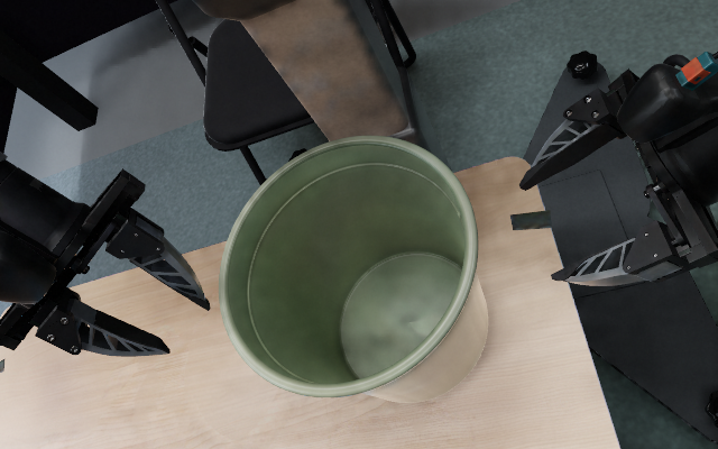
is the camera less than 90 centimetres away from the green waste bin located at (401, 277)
Yes.
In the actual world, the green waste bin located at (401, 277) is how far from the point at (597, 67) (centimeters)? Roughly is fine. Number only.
87
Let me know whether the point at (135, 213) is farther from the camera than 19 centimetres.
Yes.
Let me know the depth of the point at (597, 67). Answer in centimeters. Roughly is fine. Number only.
122
